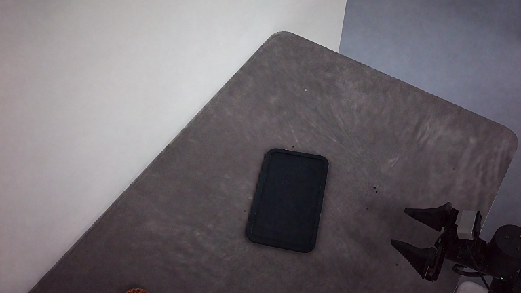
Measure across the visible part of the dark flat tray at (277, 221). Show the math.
Physical size ≈ 16.4 cm
Edges: (256, 193), (322, 206)
Apparent size = √((322 - 256)² + (206 - 193)²) = 67 px
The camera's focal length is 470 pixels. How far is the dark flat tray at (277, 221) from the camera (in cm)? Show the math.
Distance = focal length × physical size / apparent size = 470 × 16.4 / 67 = 115.0 cm
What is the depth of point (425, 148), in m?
1.232
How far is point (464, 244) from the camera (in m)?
0.836
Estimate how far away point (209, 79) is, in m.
1.292
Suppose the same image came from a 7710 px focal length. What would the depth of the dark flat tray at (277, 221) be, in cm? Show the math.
Distance = focal length × physical size / apparent size = 7710 × 16.4 / 67 = 1887.2 cm
